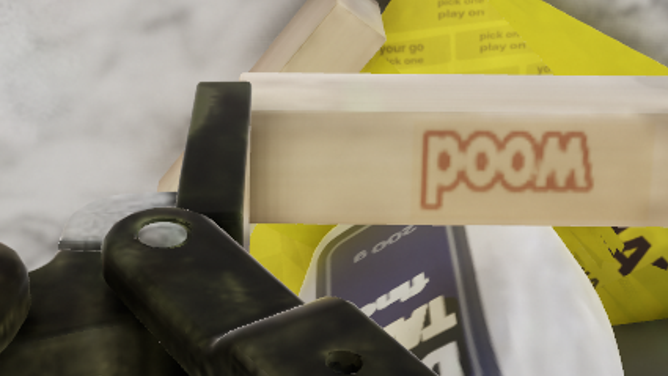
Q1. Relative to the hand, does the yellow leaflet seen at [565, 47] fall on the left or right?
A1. Right!

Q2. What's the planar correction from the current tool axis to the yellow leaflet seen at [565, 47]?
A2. Right 4.0 cm and down 3.9 cm

